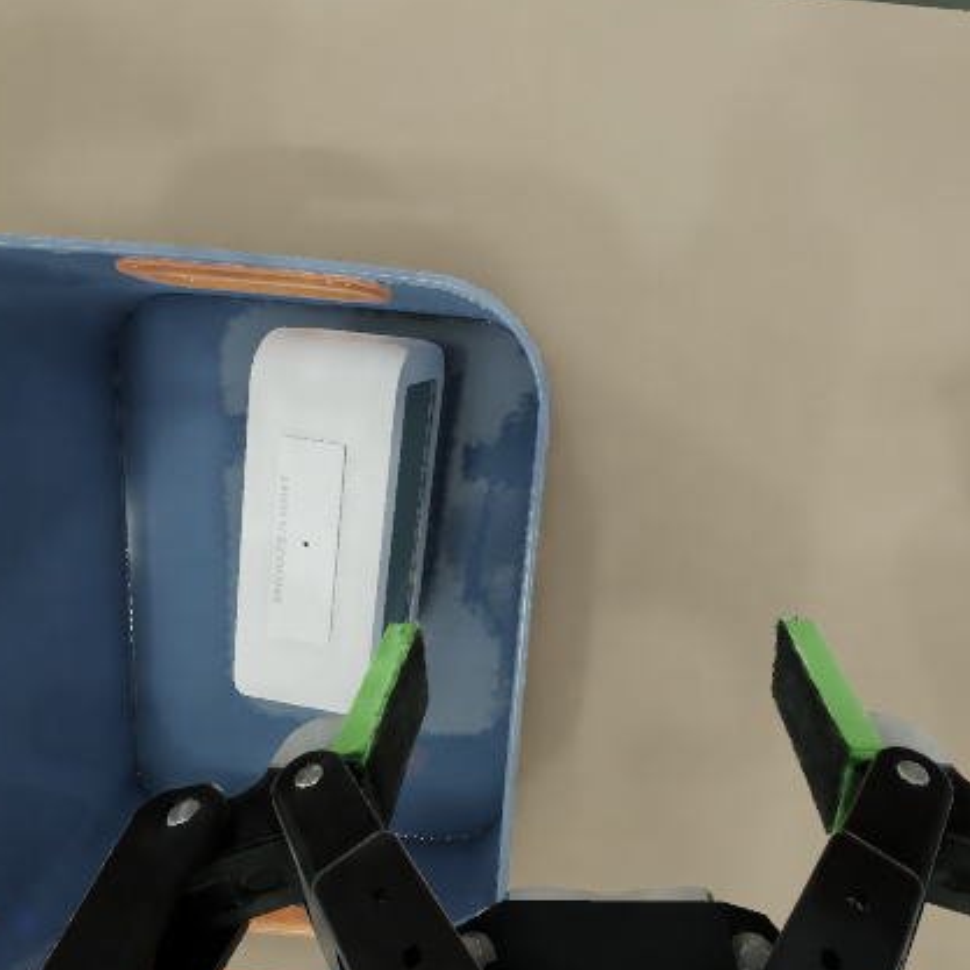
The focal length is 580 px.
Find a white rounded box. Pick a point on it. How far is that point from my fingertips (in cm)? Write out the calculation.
Where the fingertips would meet: pixel (597, 622), depth ≈ 15.9 cm
White rounded box: pixel (319, 522), depth ≈ 18.9 cm
Forward = object depth - fingertip depth = 18.9 - 15.9 = 3.0 cm
Right of the fingertips ≈ -8.8 cm
Down from the fingertips ≈ -2.3 cm
Distance = √(forward² + right² + down²) = √(3.0² + (-8.8)² + (-2.3)²) = 9.6 cm
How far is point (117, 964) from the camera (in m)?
0.07
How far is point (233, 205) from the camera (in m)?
0.25
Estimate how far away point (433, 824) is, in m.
0.29
